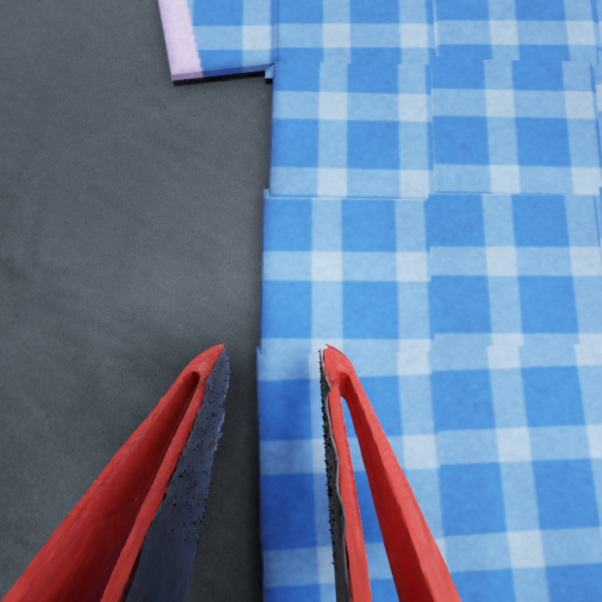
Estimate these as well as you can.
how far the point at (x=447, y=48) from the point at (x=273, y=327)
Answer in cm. It's about 16.6 cm.
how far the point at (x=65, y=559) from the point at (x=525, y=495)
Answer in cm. It's about 15.8 cm.
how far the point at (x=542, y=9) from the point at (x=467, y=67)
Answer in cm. It's about 5.3 cm.
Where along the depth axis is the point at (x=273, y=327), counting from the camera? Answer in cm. Approximately 12.3 cm.
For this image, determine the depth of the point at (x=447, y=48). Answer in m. Maybe 0.138 m.
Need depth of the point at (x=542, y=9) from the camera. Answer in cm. 14.1 cm.
